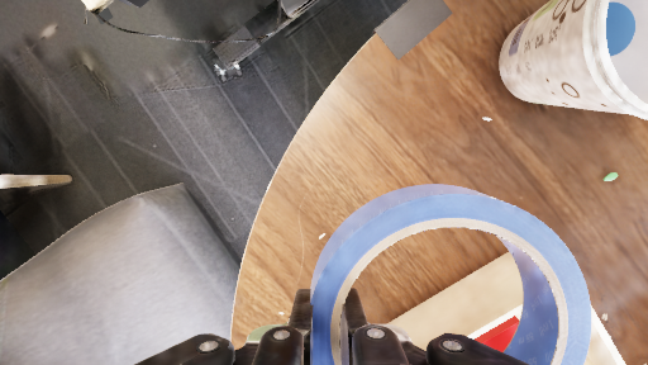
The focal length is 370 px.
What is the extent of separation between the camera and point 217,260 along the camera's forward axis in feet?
3.766

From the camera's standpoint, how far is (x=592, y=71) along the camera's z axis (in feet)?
0.528

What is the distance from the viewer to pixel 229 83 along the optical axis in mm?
1275

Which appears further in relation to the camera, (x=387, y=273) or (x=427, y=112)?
(x=387, y=273)

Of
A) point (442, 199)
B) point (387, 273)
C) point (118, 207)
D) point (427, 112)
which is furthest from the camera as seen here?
point (118, 207)

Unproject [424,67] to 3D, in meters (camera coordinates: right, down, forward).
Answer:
(0.073, -0.083, 0.271)

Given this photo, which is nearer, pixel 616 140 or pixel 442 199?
pixel 442 199

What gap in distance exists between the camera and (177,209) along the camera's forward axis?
1.132 meters

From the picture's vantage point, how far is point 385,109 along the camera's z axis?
0.276 m

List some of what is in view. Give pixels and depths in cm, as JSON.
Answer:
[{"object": "patterned white cup", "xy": [547, 58], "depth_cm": 19.9}, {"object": "blue tape", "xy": [542, 268], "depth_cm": 12.5}, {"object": "beige rod", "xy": [56, 179], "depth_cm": 127.6}]

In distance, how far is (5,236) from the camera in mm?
1383

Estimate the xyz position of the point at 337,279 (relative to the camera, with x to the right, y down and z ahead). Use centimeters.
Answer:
(0.4, 3.3, 12.6)

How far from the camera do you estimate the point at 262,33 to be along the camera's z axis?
3.594ft

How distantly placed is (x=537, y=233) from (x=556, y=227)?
0.200 m

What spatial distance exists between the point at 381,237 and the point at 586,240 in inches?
9.92

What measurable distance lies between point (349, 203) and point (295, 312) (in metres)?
0.172

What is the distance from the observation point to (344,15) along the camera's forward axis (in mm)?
1233

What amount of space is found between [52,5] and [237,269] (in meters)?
1.079
